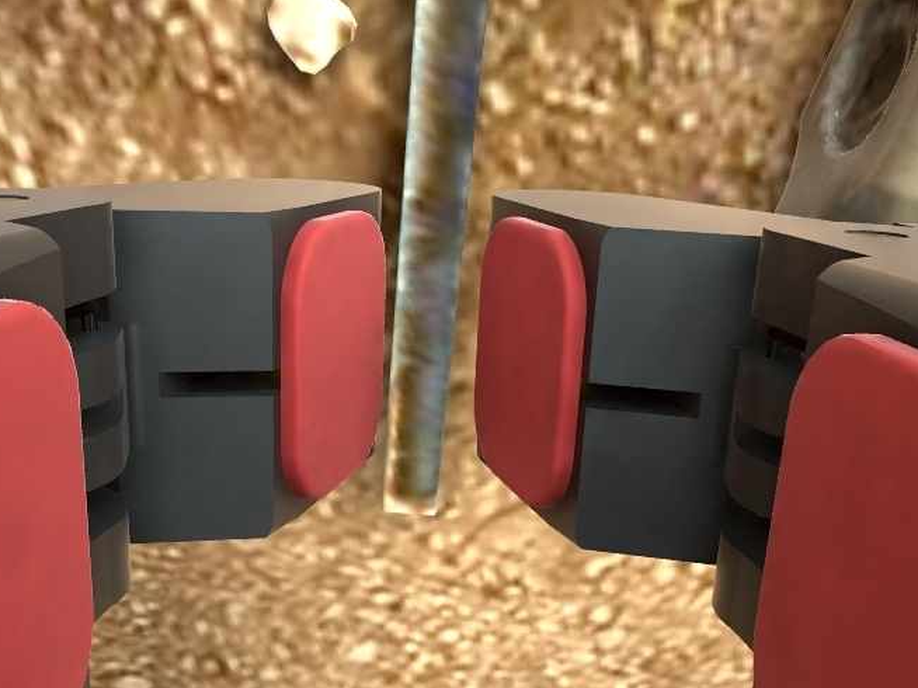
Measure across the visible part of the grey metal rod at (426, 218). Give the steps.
Physical size ≈ 1.1 cm
Endpoints: (401, 217), (465, 222)
Size in the image = sqrt((465 - 401)^2 + (222 - 217)^2) = 64 px
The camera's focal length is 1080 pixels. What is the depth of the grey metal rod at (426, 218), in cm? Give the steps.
Depth = focal length * physical size / size in the image = 1080 * 1.1 / 64 = 18.6 cm
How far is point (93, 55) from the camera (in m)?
0.185
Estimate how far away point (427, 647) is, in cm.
26.0
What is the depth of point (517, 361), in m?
0.136
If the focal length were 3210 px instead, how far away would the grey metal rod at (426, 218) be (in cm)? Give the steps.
Depth = focal length * physical size / size in the image = 3210 * 1.1 / 64 = 55.2 cm
